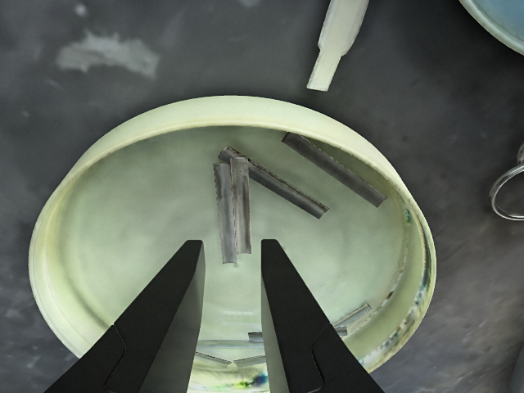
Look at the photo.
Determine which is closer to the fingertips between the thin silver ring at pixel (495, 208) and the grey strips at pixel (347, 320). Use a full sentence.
The hand is nearer to either the thin silver ring at pixel (495, 208) or the grey strips at pixel (347, 320), and that one is the grey strips.

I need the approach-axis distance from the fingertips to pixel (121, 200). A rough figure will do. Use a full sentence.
In the gripper's forward direction, the gap from the tips to pixel (121, 200) measures 1 cm.

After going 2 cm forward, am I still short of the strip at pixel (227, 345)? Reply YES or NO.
NO

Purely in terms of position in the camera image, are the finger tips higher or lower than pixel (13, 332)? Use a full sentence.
The finger tips are higher in the camera image.

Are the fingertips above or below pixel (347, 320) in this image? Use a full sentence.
The fingertips appear above pixel (347, 320) in the image.

